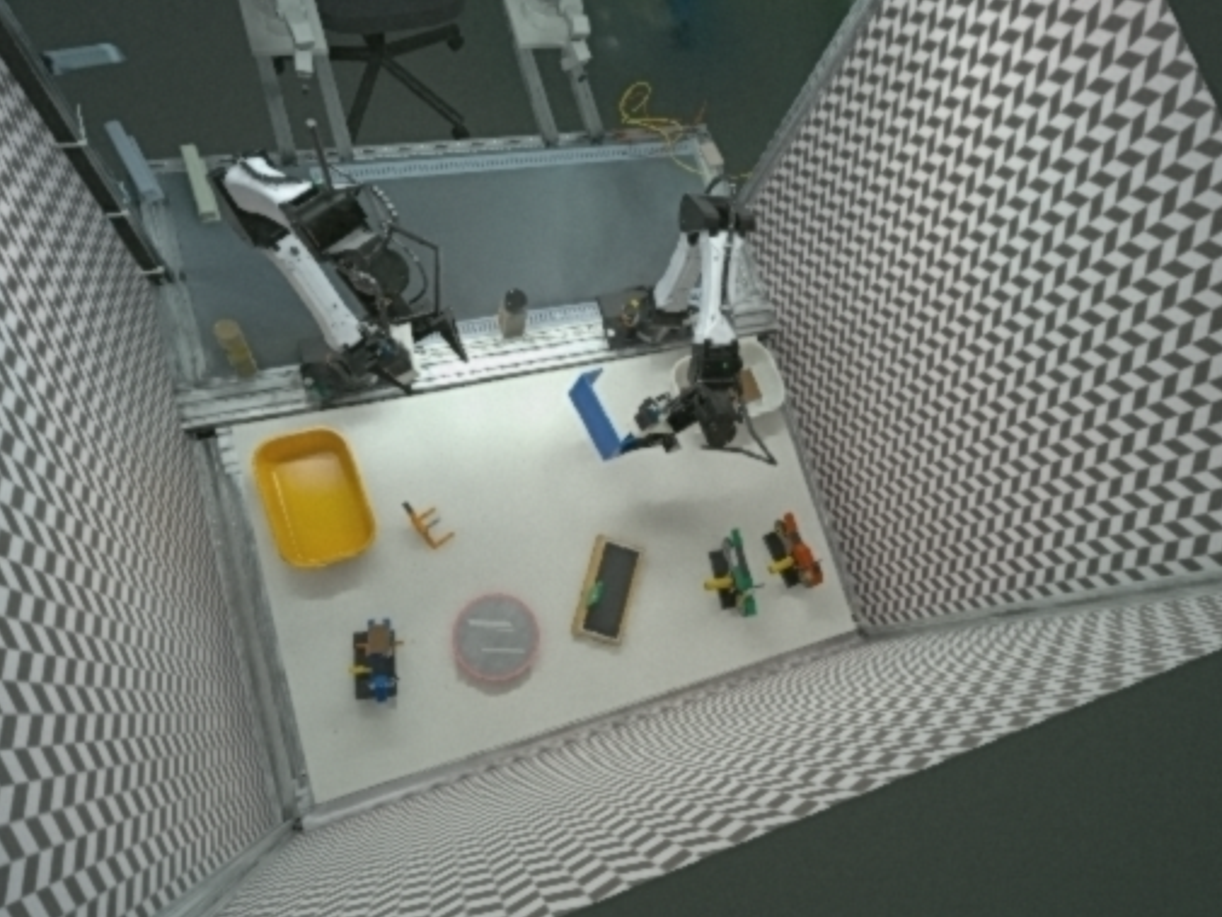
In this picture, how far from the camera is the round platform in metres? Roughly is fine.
1.4
